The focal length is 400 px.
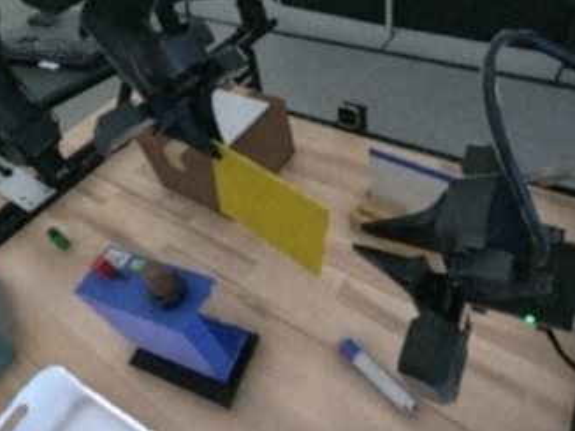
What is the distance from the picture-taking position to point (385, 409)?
1.576ft

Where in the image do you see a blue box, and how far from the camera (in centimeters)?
(189, 349), 42.8 centimeters

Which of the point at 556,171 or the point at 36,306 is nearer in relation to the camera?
the point at 556,171

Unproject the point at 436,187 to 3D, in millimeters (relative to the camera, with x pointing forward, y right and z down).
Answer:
(517, 194, -43)

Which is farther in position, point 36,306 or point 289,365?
point 36,306

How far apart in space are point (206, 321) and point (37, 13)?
4.280ft

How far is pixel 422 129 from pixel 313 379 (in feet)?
5.671

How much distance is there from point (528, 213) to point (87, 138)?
947 millimetres

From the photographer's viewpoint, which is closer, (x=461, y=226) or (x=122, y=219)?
(x=461, y=226)

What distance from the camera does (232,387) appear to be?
510mm

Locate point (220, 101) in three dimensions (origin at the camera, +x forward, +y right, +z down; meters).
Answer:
(0.672, -0.114, -0.204)

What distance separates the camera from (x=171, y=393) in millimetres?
534

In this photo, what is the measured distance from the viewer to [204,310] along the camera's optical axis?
0.594m

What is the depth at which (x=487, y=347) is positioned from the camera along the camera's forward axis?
49.8 centimetres

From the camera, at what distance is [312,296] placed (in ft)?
1.893

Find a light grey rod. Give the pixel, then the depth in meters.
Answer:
(405, 400), 0.466 meters

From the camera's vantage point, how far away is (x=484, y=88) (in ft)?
0.496

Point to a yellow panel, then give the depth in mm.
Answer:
(266, 219), 472 mm

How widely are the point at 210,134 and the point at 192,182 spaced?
0.754 ft

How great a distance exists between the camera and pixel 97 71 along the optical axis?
102.8 cm
